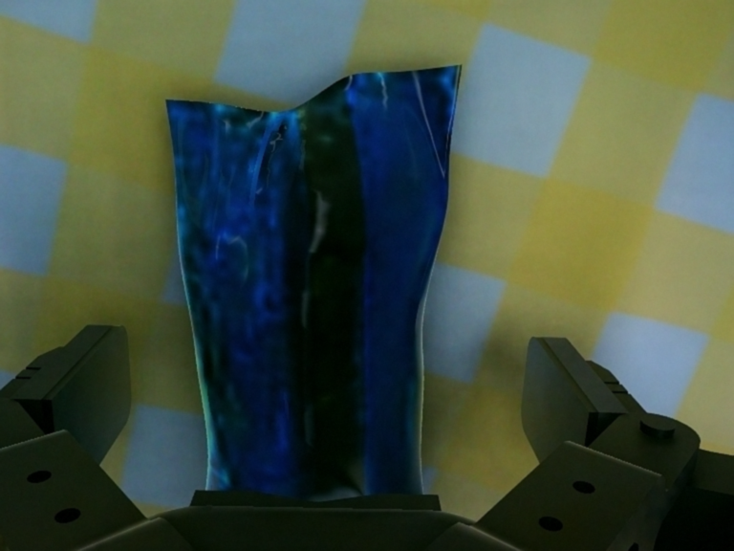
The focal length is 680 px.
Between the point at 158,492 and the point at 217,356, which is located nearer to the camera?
the point at 217,356

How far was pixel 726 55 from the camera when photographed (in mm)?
154

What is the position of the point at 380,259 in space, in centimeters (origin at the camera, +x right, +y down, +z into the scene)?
(0.3, -0.3, 13.3)

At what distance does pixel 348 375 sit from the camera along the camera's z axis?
0.452 ft

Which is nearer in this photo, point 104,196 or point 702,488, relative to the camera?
point 702,488

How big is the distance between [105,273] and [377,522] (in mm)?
109

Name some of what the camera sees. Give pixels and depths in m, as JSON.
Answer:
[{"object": "small blue packet", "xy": [361, 215], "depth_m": 0.128}]

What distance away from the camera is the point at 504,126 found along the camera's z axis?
0.515 ft

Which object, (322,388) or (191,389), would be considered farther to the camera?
(191,389)

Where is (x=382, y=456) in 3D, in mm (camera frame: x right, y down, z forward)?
(3, 40, 149)

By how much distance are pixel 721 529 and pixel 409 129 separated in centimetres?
8.4

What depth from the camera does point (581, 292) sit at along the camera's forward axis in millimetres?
168

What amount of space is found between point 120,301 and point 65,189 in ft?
0.096

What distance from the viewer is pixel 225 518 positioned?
0.079 metres

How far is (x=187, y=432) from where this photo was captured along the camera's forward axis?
17.5 cm

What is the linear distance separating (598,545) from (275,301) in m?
0.078

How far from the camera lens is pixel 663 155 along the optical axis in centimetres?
16.0

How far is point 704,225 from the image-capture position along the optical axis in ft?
0.540
